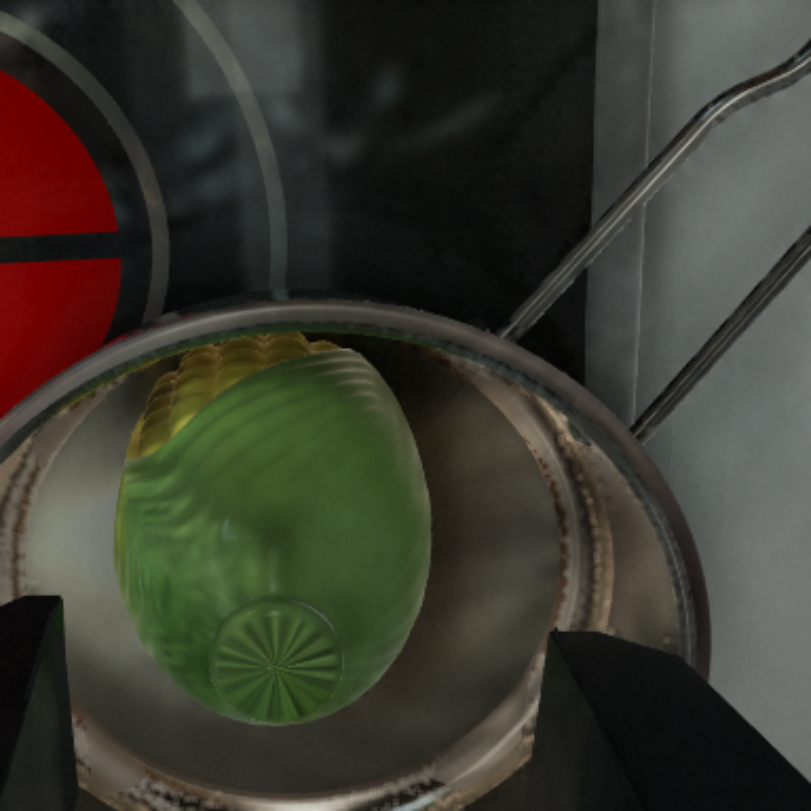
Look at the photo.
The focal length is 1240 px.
The end effector points straight at the spot at column 668, row 203 after shifting 1.8 inches to the right and 1.4 inches up.
From the hand's current position, the spot at column 790, row 205 is to the right.
To bring the fingertips to the spot at column 338, row 239, the gripper must move 0.1 inches to the right, 1.3 inches up and 2.0 inches forward.
In this image, the depth of the spot at column 790, row 205 is roughly 6.3 inches.
Depth-wise, along the approach, the spot at column 668, row 203 lies in front of the fingers by 2.2 inches.
